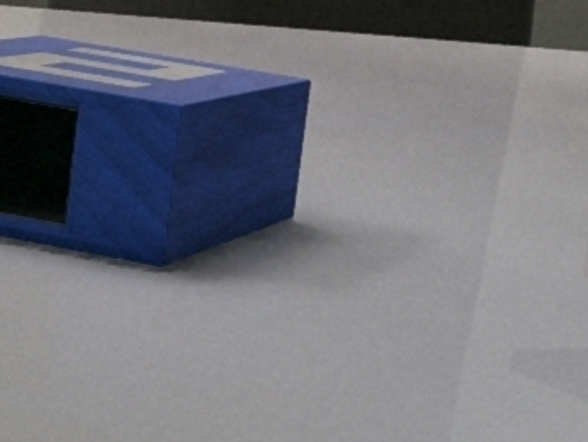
| the spot at pixel (x=143, y=300) depth from viewpoint | 23.9 cm |
| deeper of the spot at pixel (x=260, y=43) and the spot at pixel (x=267, y=211) | The spot at pixel (x=260, y=43) |
| viewer distance to the spot at pixel (x=407, y=376) | 22.0 cm |
| dist the spot at pixel (x=143, y=300) to the spot at pixel (x=536, y=279) | 6.3 cm |
| the spot at pixel (x=84, y=206) distance to camera | 25.7 cm |
